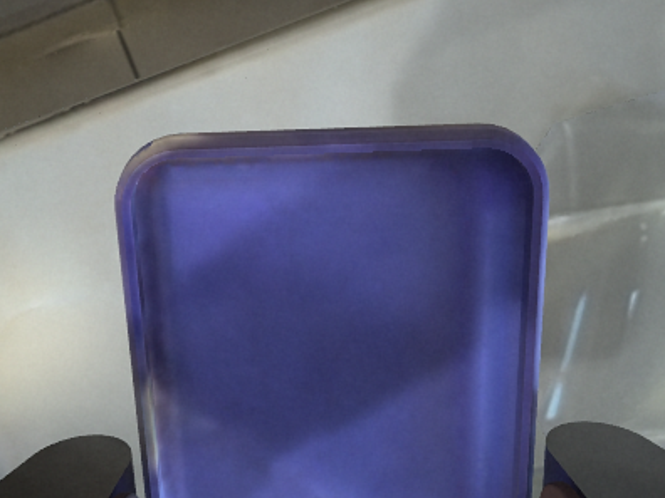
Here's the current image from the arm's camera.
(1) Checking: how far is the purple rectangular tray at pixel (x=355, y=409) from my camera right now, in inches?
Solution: 5.3 inches
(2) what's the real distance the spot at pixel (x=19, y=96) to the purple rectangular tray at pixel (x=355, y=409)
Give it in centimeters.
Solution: 103.3 centimeters
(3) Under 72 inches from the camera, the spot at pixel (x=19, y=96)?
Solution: Yes
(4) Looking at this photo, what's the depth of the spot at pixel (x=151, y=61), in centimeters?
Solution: 99.2 centimeters
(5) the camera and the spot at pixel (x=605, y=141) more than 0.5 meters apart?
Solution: No
